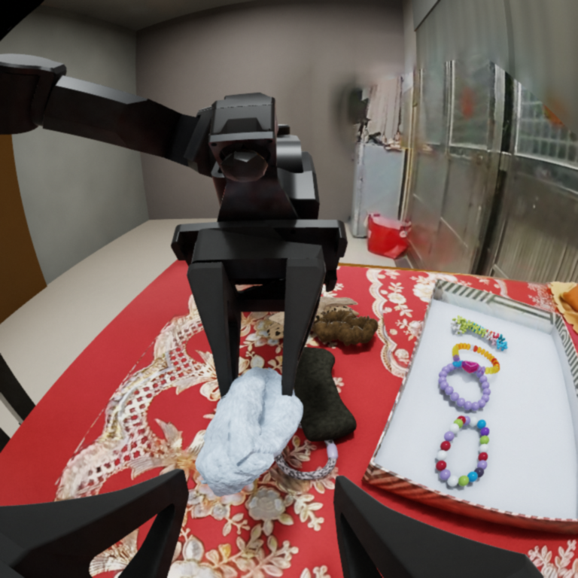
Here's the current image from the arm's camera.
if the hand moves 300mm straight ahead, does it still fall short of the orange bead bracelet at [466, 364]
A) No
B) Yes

A

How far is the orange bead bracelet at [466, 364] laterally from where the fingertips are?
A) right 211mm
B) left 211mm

A

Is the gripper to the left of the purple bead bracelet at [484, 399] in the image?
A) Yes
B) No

A

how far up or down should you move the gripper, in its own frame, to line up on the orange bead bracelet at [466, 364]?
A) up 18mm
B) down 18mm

B

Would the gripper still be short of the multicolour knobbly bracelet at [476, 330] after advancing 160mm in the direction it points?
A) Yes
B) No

A

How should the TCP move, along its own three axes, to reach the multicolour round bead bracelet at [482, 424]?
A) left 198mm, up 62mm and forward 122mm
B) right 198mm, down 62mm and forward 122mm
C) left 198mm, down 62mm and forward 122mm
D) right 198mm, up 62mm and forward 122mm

B

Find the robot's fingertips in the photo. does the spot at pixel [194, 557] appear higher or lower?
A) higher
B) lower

B

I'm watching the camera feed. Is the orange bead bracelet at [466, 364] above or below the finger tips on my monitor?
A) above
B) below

A

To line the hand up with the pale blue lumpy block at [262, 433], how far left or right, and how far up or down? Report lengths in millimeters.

Right 1mm and up 18mm

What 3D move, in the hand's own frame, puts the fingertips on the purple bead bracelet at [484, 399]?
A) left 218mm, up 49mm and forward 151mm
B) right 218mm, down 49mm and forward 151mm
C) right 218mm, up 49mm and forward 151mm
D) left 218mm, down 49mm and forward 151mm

B

